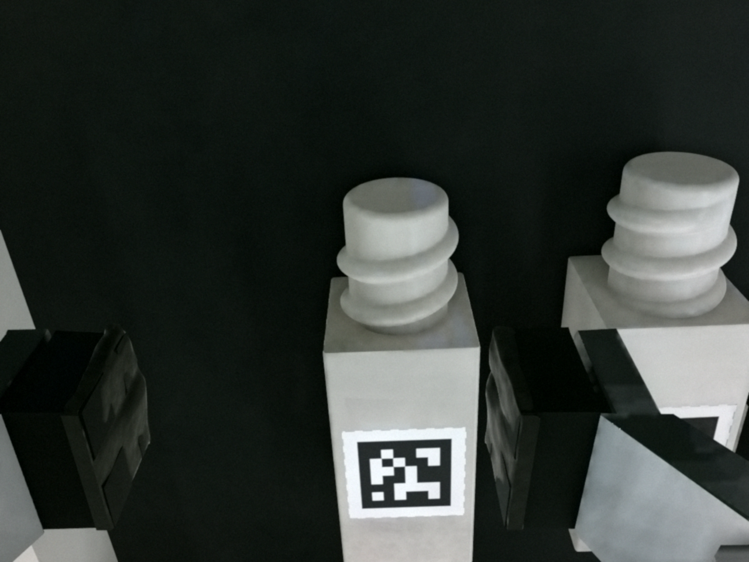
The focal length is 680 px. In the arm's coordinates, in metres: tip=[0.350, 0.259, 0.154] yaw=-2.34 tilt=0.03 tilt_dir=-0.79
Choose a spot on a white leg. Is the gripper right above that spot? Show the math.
White leg: pixel (383, 327)
Where the gripper would land: (339, 189)
Error right in the image ≈ 0.009 m
Error up in the image ≈ -0.019 m
Image right, in the arm's axes = (cos(yaw), sin(yaw)) = (cos(-2.34), sin(-2.34)) = (-0.696, -0.718)
Image up, in the arm's axes = (-sin(yaw), cos(yaw)) = (0.718, -0.696)
Move = error right × image right + error up × image up = 0.009 × (-0.696, -0.718) + (-0.019) × (0.718, -0.696) = (-0.020, 0.007) m
Target = tip + move = (0.350, 0.259) + (-0.020, 0.007) = (0.330, 0.266) m
Distance to move = √((-0.020)² + 0.007²) = 0.021 m
Lined up (within 0.02 m)? 0.021 ≥ 0.02, so no
